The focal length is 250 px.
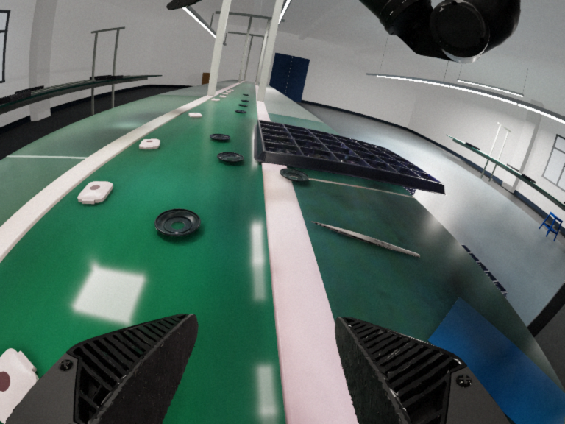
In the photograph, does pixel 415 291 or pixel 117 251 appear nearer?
pixel 117 251

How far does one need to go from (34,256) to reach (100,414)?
0.688 ft

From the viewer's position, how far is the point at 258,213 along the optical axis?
0.889 ft

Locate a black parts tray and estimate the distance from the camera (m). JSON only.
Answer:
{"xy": [271, 150], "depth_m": 0.451}

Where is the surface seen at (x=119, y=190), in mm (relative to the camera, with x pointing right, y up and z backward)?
(-200, 27, -256)

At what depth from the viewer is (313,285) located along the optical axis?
18.5cm

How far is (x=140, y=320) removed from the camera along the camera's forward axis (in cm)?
13.1

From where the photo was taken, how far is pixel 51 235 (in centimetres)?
16.4

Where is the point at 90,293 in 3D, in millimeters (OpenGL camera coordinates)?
(-138, -59, -133)

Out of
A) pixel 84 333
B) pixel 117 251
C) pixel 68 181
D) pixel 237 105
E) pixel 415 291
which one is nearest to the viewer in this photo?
pixel 84 333

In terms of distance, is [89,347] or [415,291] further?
[415,291]

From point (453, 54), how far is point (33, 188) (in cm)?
55.8

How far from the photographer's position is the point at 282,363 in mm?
125

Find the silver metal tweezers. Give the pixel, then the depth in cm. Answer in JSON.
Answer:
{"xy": [372, 241], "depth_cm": 25.1}

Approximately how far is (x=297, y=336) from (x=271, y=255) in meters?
0.079

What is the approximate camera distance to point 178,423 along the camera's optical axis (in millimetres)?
84

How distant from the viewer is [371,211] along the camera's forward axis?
0.324 metres

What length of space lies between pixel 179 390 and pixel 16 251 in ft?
0.669

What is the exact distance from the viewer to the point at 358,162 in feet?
1.619
